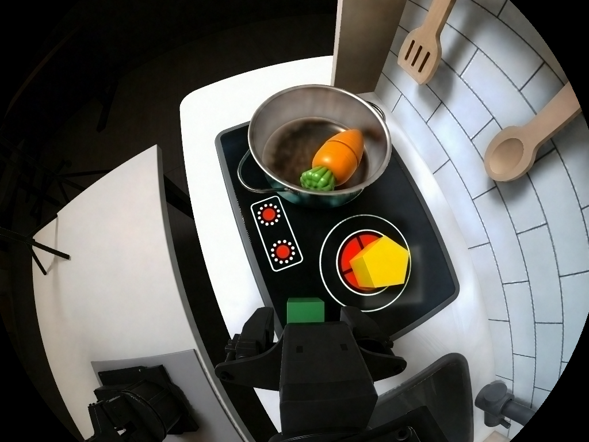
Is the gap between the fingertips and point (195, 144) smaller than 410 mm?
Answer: Yes
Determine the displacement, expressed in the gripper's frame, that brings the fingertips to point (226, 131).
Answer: Left 89 mm, up 173 mm and forward 88 mm
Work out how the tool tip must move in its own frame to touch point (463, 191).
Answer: Right 170 mm, up 104 mm and forward 33 mm
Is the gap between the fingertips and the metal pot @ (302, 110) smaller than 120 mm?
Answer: No
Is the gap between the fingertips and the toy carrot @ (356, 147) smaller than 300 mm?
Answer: Yes
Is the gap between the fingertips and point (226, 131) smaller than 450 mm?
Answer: Yes
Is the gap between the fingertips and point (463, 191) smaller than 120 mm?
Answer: No
